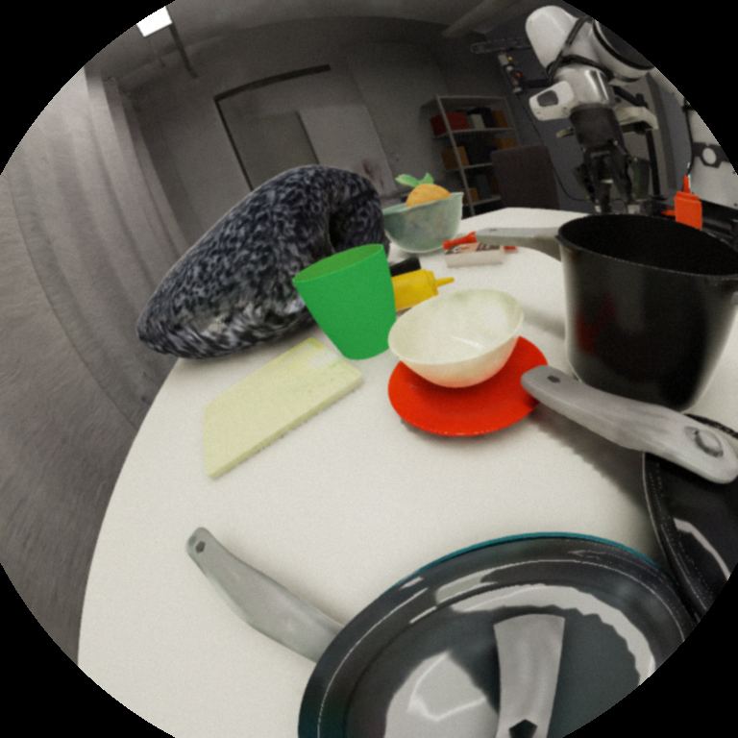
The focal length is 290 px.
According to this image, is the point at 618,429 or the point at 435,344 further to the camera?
the point at 435,344

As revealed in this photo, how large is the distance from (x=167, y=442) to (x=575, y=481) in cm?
32.9

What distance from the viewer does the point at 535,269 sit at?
28.0 cm

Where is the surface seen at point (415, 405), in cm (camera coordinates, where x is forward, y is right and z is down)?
(15.8, 2.6, 2.0)

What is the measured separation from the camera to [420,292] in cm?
26.8

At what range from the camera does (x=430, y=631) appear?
0.054 m

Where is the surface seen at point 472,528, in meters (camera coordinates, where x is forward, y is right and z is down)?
(0.102, 0.043, 0.066)

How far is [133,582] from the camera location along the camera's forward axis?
4.23 inches

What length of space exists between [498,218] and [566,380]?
613 mm

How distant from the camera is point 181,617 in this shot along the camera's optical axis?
0.291ft

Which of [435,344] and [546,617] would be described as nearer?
[546,617]

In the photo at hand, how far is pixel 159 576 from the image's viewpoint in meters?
0.112

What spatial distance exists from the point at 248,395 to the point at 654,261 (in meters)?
0.343

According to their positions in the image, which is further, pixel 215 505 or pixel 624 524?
pixel 215 505

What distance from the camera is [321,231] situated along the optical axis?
10.19 inches

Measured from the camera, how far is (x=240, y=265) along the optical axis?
0.242 m

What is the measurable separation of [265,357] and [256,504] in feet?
0.649
